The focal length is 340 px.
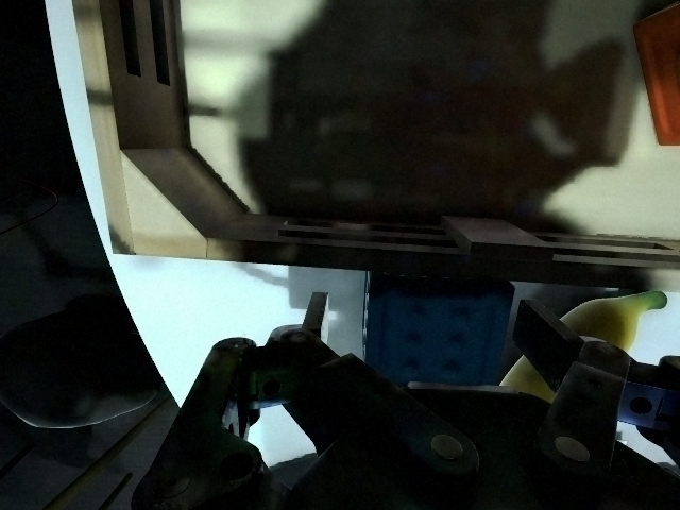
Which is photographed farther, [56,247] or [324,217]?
[56,247]

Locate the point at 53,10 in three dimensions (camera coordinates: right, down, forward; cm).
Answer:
(-13.0, -11.1, 15.5)

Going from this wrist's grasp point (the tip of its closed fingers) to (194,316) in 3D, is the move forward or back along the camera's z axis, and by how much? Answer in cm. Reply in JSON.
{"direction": "forward", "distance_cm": 3.2}

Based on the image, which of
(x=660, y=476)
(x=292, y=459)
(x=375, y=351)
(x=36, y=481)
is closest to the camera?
(x=660, y=476)

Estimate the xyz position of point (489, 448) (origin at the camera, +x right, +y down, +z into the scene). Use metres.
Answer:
(0.032, 0.042, 0.075)

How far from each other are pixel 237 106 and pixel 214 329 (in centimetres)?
12.4

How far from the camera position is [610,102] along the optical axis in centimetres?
15.1

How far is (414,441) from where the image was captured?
69 mm

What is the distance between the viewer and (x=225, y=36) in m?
0.151

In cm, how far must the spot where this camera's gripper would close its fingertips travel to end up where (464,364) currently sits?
3.8

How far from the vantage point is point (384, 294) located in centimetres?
13.1

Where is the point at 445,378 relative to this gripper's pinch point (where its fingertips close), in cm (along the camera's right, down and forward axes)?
(0.6, 2.8, -2.6)

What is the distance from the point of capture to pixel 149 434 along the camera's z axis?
3.924 ft

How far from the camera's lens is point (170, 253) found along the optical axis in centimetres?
13.2

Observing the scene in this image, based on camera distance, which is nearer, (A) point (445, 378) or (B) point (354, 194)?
(A) point (445, 378)

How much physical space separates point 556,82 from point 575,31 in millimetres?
20

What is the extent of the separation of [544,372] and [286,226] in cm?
11.8

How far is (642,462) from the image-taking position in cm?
7.2

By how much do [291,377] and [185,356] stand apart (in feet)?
0.425

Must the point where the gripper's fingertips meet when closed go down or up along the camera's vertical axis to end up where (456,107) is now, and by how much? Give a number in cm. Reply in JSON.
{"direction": "up", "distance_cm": 9.0}

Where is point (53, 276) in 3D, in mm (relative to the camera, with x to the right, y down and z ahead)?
(-855, 65, 1024)

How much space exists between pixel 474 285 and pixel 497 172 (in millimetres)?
66

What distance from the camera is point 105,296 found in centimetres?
103.6

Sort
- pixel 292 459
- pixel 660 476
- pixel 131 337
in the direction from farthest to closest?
pixel 131 337 > pixel 292 459 > pixel 660 476

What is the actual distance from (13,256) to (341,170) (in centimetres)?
128.2

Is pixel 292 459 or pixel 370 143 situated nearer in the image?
pixel 370 143

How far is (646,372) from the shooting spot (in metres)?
0.106
